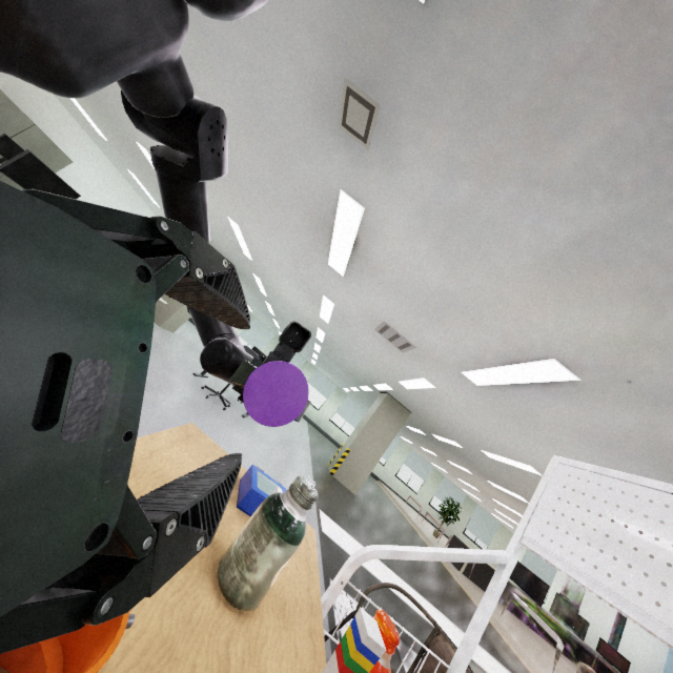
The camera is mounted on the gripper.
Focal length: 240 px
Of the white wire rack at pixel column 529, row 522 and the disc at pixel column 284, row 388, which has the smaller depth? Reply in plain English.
The disc is closer.
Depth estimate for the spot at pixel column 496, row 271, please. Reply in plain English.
It's 167.5 centimetres away.
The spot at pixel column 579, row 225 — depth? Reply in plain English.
118.6 centimetres from the camera.
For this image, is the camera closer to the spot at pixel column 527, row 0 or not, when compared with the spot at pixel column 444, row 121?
yes
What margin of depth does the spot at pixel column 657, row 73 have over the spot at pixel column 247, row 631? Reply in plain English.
Something like 52.0 centimetres.
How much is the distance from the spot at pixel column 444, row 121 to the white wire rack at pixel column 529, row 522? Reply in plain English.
Roughly 164.8 centimetres.
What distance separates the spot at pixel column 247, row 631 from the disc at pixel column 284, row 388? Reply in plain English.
Roughly 25.6 centimetres in a straight line.
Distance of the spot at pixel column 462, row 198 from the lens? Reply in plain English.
About 144.8 centimetres from the camera.
